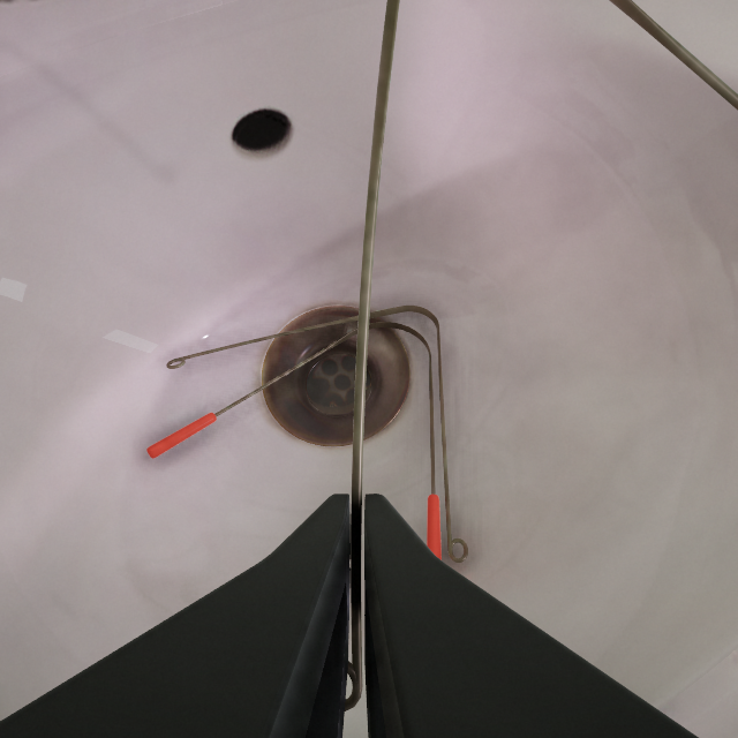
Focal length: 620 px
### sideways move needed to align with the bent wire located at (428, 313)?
Right: 0.03 m

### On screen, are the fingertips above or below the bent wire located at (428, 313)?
Below

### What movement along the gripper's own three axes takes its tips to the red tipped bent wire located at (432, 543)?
Right: 0.03 m, down: 0.09 m, forward: 0.11 m

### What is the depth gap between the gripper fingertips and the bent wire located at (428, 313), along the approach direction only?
0.21 m

